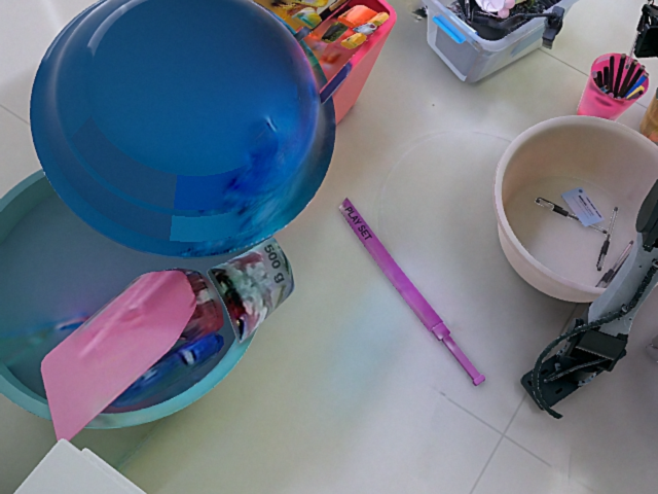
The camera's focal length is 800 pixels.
**Distance from camera: which is greater, the beige basin @ (533, 171) or the surface at (270, 226)? Use a full sentence.**
Looking at the beige basin @ (533, 171) and the surface at (270, 226), the one further back is the beige basin @ (533, 171).

**Does the printed bag @ (253, 288) appear deeper in the image than the pink cup @ (613, 111)? (Y/N)**
N

**Depth reading at the surface at (99, 42)? Tell me briefly.**
The surface at (99, 42) appears at a camera distance of 1.18m.

**Compare the depth of the clear storage box @ (453, 48) and the surface at (229, 250). Which is farther? Use a full sentence.**
Of the clear storage box @ (453, 48) and the surface at (229, 250), the one farther from the camera is the clear storage box @ (453, 48).

